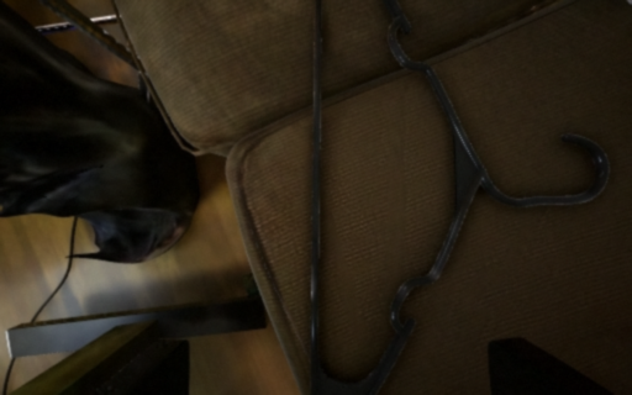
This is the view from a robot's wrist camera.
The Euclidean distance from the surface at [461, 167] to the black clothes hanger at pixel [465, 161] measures 0.007m.
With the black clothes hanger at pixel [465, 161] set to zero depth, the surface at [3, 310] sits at 0.499m.
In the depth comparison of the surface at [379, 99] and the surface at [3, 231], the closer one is the surface at [379, 99].
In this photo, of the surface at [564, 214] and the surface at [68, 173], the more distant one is the surface at [68, 173].
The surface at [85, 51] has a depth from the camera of 0.695m.
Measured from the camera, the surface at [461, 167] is 0.195m away.
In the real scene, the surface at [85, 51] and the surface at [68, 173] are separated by 0.557m, point to point.
